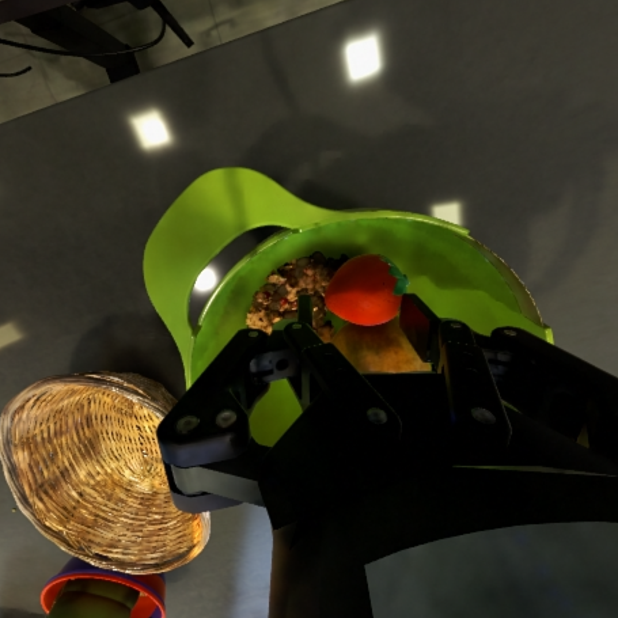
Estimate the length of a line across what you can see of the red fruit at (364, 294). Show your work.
Actual size ≈ 4.5 cm
Edge pixels: (351, 322), (384, 256)
Apparent size = sqrt((384 - 351)^2 + (322 - 256)^2) = 74 px
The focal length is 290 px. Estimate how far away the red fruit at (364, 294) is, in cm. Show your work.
Depth = focal length * actual size / apparent size = 290 * 4.5 / 74 = 17.6 cm
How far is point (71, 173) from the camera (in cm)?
20.0
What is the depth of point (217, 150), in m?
0.19
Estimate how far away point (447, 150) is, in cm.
19.0
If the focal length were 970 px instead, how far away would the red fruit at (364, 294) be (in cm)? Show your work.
Depth = focal length * actual size / apparent size = 970 * 4.5 / 74 = 59.0 cm
